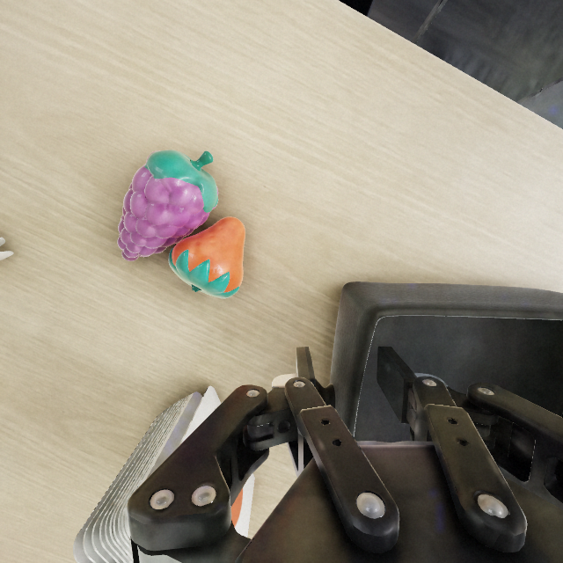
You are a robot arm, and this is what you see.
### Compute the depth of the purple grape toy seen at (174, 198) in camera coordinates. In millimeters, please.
151 mm

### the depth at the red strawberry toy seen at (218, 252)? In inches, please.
6.4 in

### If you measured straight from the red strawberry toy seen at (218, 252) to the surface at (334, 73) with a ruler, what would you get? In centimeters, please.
13.0 cm

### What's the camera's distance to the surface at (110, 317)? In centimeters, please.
21.0 cm

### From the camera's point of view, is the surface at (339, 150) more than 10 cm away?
yes

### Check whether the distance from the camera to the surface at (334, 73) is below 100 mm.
no

